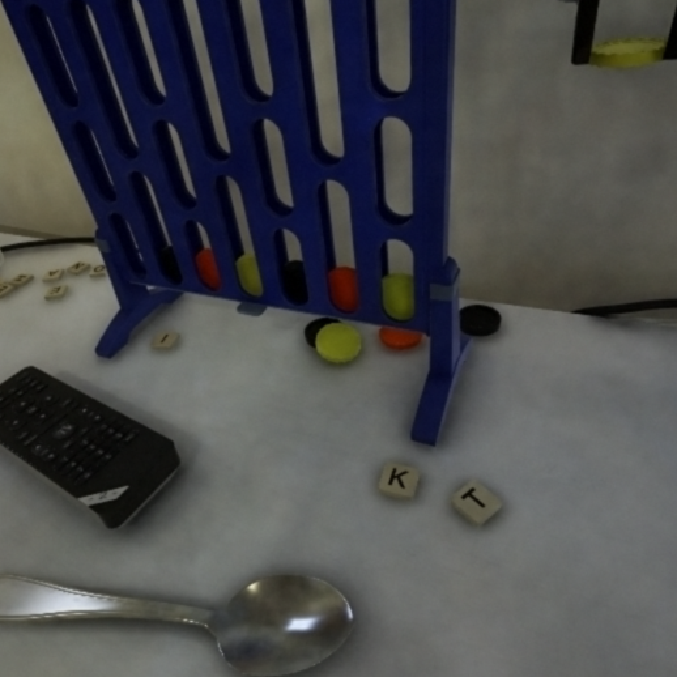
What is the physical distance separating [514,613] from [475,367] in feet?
0.519

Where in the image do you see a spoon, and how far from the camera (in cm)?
(296, 631), 22.0 cm

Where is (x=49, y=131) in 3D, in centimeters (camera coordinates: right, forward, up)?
(-35.0, 57.9, 25.0)

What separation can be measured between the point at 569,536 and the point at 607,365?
0.436 feet

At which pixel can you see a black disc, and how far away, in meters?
[485,316], 0.381 meters

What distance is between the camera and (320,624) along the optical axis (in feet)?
0.708

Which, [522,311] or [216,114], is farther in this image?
[216,114]

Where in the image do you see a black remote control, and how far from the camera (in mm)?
(96, 456), 280 mm

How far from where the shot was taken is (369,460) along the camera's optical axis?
0.965 ft

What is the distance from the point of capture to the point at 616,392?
31.7 centimetres

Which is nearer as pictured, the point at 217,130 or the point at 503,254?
the point at 503,254

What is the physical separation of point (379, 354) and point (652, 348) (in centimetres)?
18.0

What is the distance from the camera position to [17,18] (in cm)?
27.7

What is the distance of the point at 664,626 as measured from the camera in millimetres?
216

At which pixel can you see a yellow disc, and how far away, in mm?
[644,46], 237 mm

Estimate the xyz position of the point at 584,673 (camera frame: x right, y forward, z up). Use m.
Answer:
(0.097, 0.205, -0.132)

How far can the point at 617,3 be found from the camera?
299 millimetres

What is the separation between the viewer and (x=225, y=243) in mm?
321

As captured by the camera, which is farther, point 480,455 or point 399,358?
point 399,358

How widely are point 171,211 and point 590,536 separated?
0.301 m

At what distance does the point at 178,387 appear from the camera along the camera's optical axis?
36.0 cm
